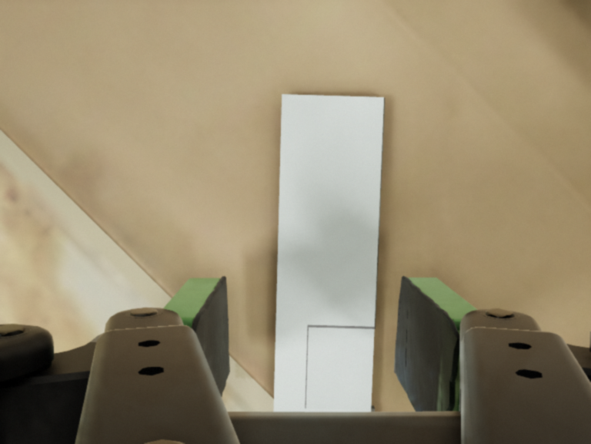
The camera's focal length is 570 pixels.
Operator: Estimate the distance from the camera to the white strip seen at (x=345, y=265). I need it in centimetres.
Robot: I'd estimate 14.4 cm.
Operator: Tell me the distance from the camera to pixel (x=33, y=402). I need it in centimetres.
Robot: The depth is 8.1 cm.
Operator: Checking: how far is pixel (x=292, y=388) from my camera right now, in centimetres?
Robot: About 14.7 cm from the camera.
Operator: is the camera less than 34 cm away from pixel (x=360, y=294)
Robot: Yep
